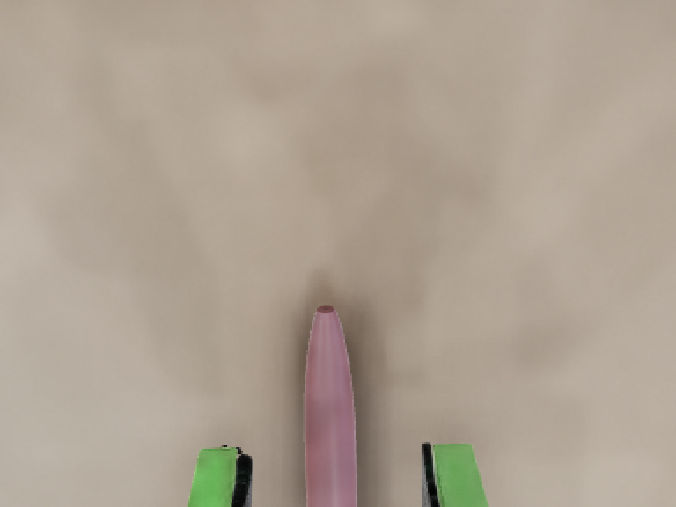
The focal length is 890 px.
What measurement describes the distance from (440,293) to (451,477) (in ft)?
0.12

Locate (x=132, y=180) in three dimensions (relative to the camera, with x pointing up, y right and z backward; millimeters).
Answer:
(13, -37, -161)

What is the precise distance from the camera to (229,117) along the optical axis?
157mm

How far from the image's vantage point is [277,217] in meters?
0.16

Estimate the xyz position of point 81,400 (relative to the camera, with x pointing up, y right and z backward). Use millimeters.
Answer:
(-29, -51, -177)

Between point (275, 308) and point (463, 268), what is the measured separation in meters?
0.04

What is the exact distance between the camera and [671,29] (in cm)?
15.3

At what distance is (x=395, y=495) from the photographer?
7.38 inches

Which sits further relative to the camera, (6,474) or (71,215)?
(6,474)

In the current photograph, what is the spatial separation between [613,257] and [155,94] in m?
0.09

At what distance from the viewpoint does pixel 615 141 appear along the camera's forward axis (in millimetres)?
160

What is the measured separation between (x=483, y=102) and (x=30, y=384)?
10.3 cm

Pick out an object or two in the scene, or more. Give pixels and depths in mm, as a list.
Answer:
- dusky pink pen (323,462): 172 mm

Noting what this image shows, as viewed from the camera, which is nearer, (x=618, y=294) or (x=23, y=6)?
(x=23, y=6)

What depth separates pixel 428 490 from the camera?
144 mm

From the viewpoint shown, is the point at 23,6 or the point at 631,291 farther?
the point at 631,291

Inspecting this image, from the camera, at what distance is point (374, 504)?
188mm

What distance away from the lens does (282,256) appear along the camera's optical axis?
167mm
